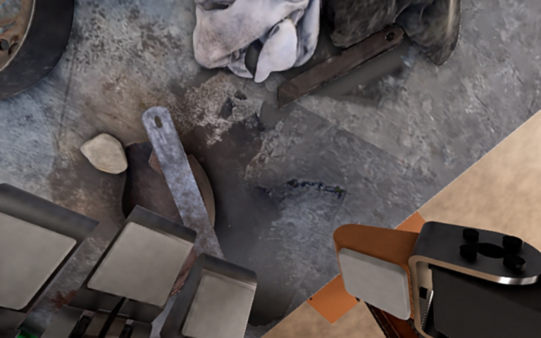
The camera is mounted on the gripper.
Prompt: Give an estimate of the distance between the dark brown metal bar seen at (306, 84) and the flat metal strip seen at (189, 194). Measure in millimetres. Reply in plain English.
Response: The estimated distance from the flat metal strip seen at (189, 194) to the dark brown metal bar seen at (306, 84) is 173 millimetres.

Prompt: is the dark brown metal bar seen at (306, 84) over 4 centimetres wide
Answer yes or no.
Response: No

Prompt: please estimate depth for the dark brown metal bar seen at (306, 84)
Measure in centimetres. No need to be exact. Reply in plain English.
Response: From the viewpoint of this photo, the dark brown metal bar seen at (306, 84) is 23 centimetres away.

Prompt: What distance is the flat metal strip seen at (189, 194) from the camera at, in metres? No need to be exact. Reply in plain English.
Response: The depth of the flat metal strip seen at (189, 194) is 0.21 metres.

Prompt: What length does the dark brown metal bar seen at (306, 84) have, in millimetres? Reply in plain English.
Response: Judging from the image, the dark brown metal bar seen at (306, 84) is about 154 millimetres long.

